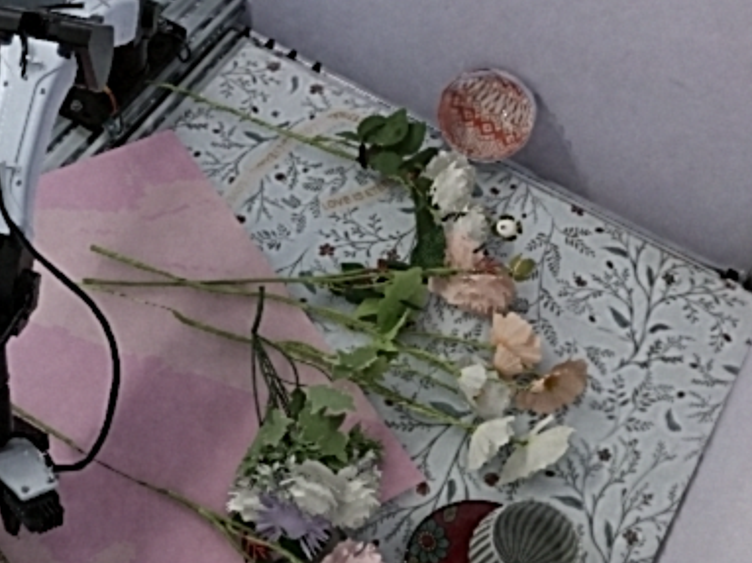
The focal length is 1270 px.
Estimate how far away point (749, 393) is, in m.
1.258
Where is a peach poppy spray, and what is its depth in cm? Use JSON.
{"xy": [509, 344], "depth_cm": 134.4}
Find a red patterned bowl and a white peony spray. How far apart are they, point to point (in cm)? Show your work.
Red patterned bowl: at (493, 101), depth ~ 155.1 cm
White peony spray: at (448, 179), depth ~ 144.2 cm
Difference across the image ~ 12.9 cm
Depth difference = 155.1 - 144.2 = 10.9 cm
Distance = sqrt(difference across the image**2 + depth difference**2) = sqrt(12.9**2 + 10.9**2) = 16.9 cm
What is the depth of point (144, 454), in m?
1.263
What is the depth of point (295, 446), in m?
1.208
